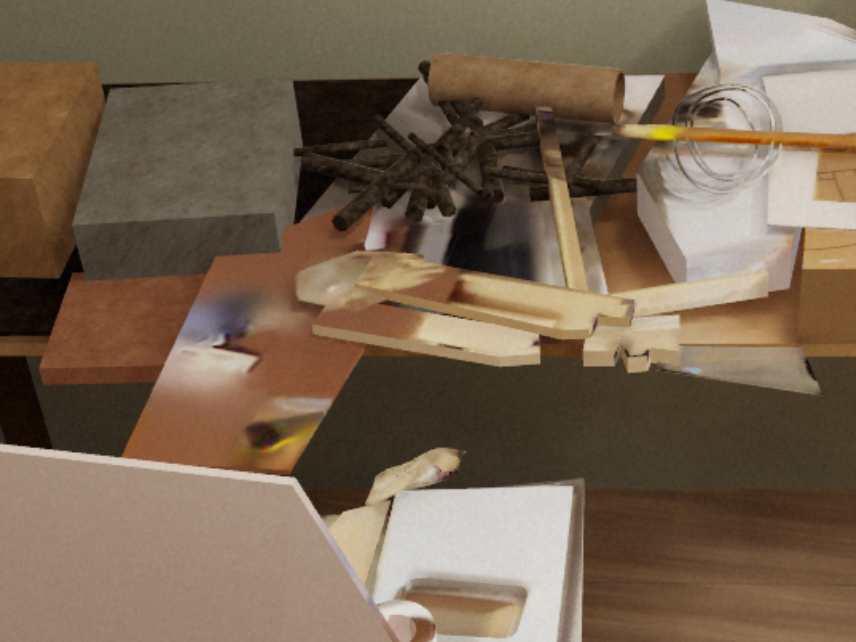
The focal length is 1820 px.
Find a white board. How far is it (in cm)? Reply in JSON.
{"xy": [455, 529], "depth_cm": 186.1}
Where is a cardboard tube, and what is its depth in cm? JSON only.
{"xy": [533, 80], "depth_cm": 223.9}
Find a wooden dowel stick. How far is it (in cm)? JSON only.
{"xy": [732, 136], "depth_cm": 207.5}
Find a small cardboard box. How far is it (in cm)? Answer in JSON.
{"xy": [853, 287], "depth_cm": 191.0}
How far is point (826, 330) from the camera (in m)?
1.95
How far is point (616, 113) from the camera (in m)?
2.27
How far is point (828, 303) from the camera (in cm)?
192.6
